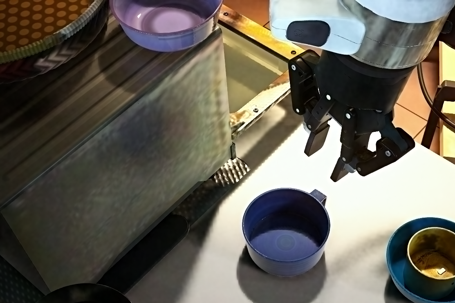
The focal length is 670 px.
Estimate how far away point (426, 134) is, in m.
1.252
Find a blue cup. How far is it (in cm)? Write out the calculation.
Pixel: (292, 237)
Endpoints: (286, 187), (286, 276)
Size in pixels = 276 - 187 = 89 px
Actual size: about 11.3 cm
Distance from the camera = focal length * actual size / size in pixels = 670 * 11.3 / 89 = 85.1 cm
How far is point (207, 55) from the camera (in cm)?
72.5
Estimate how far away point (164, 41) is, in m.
0.665
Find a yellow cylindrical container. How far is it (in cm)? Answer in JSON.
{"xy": [444, 254], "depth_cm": 82.8}
